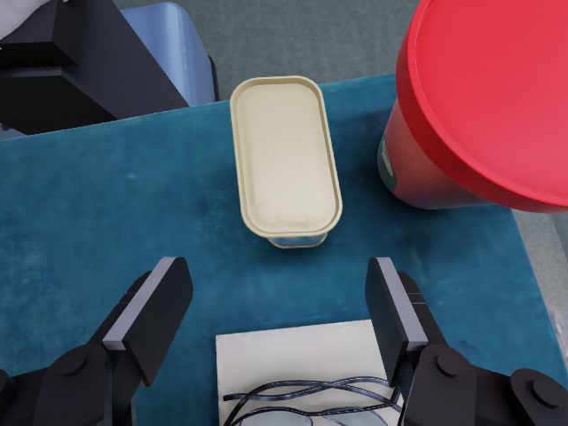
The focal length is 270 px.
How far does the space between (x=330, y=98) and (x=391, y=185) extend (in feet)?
0.321

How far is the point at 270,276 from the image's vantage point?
0.210m

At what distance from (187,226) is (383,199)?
6.40 inches

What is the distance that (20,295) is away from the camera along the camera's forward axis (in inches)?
8.83

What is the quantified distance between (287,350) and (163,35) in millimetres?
789

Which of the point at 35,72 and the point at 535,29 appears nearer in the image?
the point at 535,29

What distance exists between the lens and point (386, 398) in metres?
0.184

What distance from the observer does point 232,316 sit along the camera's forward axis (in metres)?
0.207

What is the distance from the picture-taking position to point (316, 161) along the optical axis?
13.6 centimetres

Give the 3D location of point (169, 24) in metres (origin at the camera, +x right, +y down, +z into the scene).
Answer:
(-0.283, -0.474, 0.691)

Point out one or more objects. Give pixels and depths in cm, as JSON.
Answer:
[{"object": "eyeglasses", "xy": [363, 420], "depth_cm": 17.4}]

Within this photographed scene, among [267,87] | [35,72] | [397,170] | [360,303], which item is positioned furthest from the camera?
[35,72]

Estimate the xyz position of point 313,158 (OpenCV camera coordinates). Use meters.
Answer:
(0.016, -0.028, 0.136)

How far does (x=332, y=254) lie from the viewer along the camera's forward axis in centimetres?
21.0

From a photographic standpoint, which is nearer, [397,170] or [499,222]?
[397,170]

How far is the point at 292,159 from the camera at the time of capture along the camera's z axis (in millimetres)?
137

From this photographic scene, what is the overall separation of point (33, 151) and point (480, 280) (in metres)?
0.388

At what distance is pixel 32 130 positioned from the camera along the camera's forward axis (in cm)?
36.4
